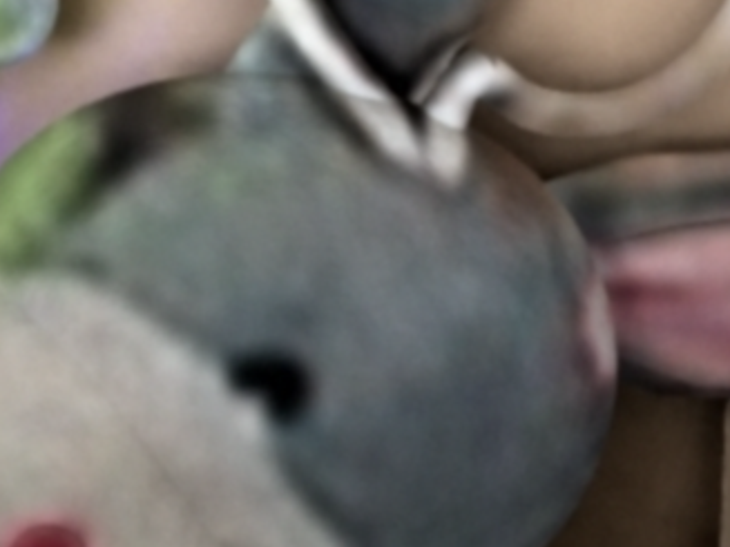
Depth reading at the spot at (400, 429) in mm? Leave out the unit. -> 80
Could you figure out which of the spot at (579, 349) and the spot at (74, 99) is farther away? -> spot at (74, 99)
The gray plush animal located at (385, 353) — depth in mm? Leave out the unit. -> 79
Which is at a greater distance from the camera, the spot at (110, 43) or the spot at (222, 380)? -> spot at (110, 43)
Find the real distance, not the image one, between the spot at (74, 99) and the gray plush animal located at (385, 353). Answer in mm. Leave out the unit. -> 40
